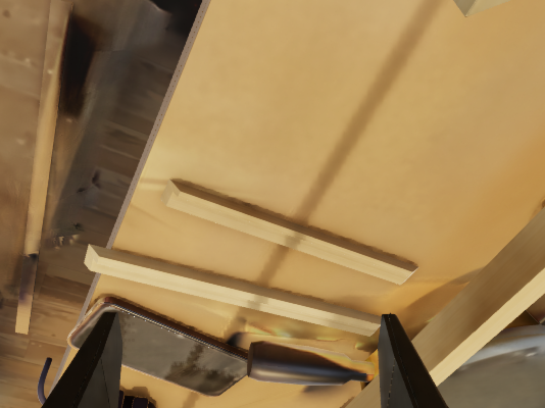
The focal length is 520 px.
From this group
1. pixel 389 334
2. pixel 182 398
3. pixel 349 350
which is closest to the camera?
pixel 389 334

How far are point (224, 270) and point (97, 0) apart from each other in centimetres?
86.4

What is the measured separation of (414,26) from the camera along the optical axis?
0.300 m

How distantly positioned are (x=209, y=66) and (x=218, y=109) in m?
0.030

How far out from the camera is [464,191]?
382 millimetres

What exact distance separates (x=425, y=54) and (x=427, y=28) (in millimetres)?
16

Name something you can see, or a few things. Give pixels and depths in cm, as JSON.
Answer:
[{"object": "long pale wood strip", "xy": [449, 337], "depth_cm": 23.5}]

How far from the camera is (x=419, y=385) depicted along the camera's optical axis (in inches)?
3.97

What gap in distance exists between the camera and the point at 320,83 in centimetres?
32.2

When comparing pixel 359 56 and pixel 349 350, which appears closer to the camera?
pixel 359 56

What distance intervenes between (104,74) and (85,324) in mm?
856

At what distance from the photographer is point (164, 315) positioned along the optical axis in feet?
1.539

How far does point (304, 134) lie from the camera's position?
1.136ft

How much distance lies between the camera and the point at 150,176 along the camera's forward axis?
0.366m

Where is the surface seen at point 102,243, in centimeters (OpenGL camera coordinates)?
(-50.4, -11.6, -153.2)

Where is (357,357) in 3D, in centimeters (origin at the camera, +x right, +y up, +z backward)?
(8.5, -15.3, -52.0)

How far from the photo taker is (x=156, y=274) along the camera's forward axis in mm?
417

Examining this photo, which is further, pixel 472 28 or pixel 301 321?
pixel 301 321
